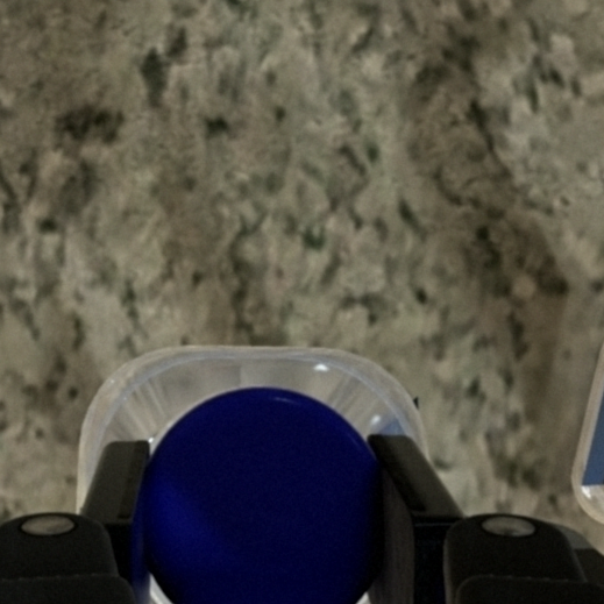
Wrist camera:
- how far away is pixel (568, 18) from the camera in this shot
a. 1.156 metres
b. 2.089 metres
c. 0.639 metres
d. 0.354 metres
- d
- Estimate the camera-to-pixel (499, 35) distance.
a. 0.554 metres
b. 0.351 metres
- b
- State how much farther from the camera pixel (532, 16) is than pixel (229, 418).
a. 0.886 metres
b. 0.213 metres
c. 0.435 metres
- b
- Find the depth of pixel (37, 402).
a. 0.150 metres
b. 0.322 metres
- b
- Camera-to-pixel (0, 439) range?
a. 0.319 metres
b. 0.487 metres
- a
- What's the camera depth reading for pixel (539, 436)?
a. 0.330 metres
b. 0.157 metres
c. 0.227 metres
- a
